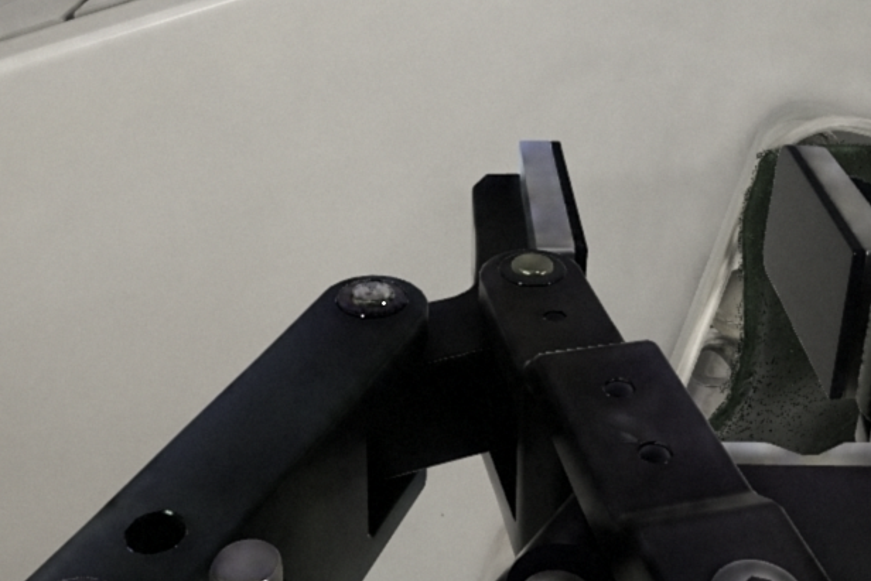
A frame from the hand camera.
The left/right displacement of the surface at (28, 81) relative to the tool tip is 17.7 cm left.
The left/right displacement of the surface at (714, 163) relative to the tool tip is 5.8 cm right.
In the pointing direction, the distance still to close between the jaws and the surface at (28, 81) is 19.8 cm.
The gripper's remaining advance to be level with the surface at (714, 163) is 19.6 cm.
